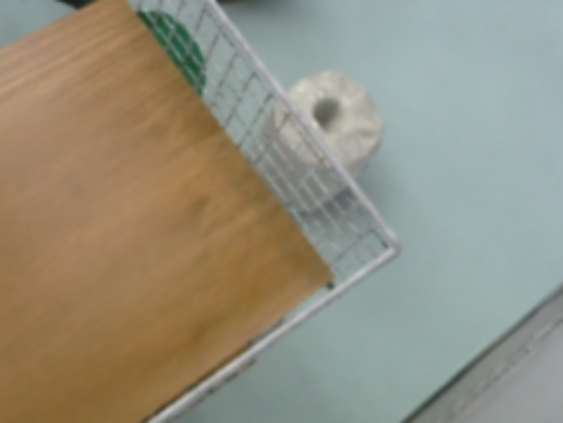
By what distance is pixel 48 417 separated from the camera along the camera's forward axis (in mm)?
398

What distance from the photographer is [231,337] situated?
0.435m

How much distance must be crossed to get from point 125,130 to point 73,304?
9.3 cm

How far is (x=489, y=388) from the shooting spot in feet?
3.092

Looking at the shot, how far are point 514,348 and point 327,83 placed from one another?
358 mm

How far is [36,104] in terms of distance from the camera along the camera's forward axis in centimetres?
44.4

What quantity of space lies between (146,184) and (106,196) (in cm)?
2.1

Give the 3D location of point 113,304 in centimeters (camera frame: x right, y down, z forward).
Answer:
(-7.9, 4.4, 42.3)

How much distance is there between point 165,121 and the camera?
46.1cm

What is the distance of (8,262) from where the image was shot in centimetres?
41.5

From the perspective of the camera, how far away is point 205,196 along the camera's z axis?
0.455 meters

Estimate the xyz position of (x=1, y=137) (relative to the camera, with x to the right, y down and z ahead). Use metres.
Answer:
(-0.136, -0.036, 0.433)

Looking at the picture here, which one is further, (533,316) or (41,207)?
(533,316)

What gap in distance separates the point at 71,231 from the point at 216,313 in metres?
0.080

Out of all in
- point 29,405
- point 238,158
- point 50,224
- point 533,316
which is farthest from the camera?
point 533,316

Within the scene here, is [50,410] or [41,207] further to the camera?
[41,207]

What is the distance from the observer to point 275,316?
445 mm

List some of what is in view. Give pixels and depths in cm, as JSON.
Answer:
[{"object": "white wire shelf", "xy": [383, 226], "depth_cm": 40.1}]
